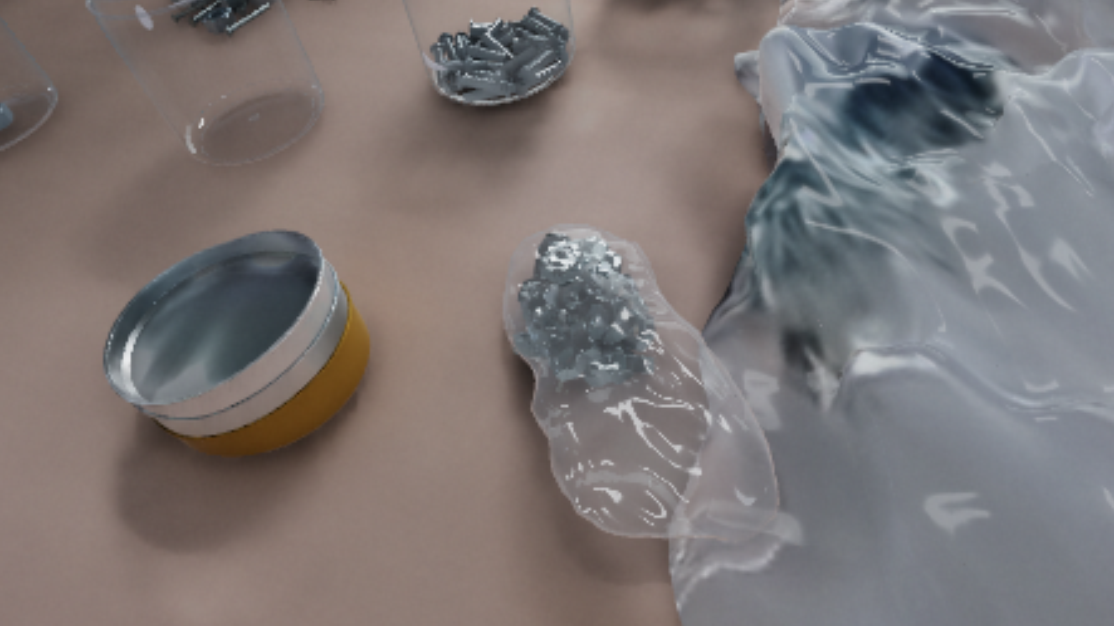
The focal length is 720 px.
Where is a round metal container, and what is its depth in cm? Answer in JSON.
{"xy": [277, 300], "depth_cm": 27.0}
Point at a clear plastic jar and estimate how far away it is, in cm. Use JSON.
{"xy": [235, 64], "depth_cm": 33.9}
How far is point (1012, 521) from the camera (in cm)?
18.0
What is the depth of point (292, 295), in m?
0.269
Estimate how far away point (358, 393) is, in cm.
27.7
